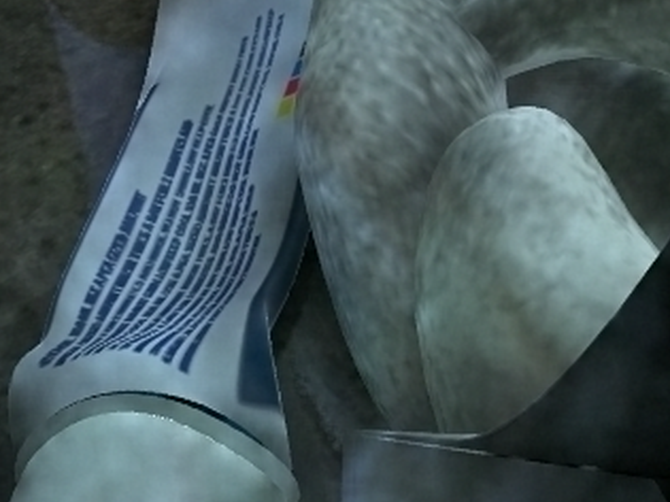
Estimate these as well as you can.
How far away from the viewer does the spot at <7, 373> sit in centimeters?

The camera is 13.0cm from the spot at <7, 373>.

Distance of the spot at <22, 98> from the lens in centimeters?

About 16.7cm from the camera.

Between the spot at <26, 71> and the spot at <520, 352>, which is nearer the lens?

The spot at <520, 352> sits closer.

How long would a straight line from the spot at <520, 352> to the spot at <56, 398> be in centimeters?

I get 5.5cm.

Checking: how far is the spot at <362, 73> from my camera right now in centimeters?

10.8cm from the camera.

